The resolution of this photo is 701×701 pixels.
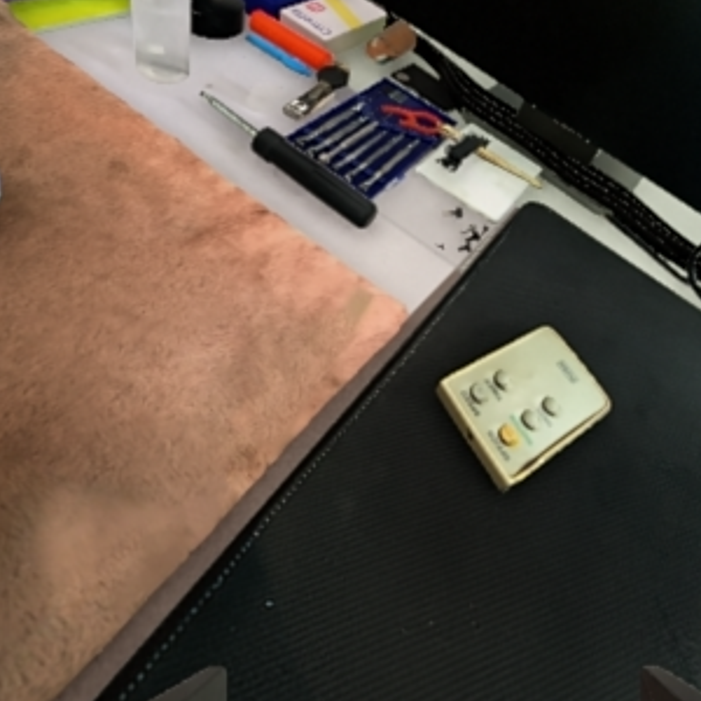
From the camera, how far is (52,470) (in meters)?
0.209

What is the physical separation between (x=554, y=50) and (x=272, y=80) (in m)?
0.192

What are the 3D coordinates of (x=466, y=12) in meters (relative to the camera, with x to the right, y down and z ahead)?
(0.073, -0.209, 0.281)

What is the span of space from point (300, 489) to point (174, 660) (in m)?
0.061

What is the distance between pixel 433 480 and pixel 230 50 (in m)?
0.320

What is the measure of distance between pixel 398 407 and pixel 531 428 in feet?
0.203

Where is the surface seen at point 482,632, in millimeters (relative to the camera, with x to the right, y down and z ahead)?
(54, 100, 207)

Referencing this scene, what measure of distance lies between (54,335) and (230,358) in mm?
66

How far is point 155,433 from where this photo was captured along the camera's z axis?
0.723ft

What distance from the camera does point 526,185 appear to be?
34.0 cm

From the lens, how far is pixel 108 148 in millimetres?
285

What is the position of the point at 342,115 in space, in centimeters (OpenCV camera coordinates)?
(0.0, -16.2, 33.7)

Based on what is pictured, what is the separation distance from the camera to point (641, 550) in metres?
0.231

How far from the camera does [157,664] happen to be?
0.192 m

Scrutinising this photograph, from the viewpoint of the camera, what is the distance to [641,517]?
23.8 cm

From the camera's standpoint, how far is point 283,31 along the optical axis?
1.173ft

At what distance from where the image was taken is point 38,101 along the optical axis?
28.9 cm
